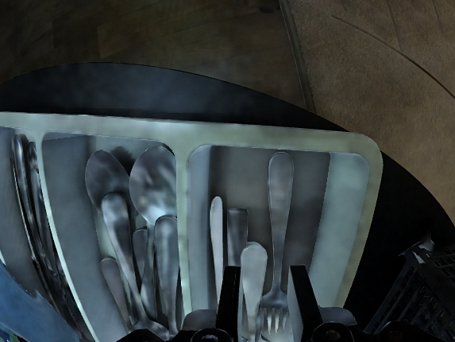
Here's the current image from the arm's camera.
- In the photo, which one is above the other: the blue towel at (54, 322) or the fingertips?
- The fingertips
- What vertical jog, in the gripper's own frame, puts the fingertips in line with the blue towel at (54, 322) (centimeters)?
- 10.4 cm down
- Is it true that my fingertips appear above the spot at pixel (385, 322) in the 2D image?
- Yes
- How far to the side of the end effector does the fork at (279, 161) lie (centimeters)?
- 1.1 cm to the right
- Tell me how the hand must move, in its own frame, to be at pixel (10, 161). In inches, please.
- 8.5 in to the left, 1.6 in up, 1.8 in forward
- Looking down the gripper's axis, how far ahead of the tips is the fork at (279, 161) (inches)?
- 2.3 in
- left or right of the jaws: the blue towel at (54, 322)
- Left
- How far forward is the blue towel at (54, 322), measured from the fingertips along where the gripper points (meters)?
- 0.014 m
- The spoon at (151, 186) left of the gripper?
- Yes
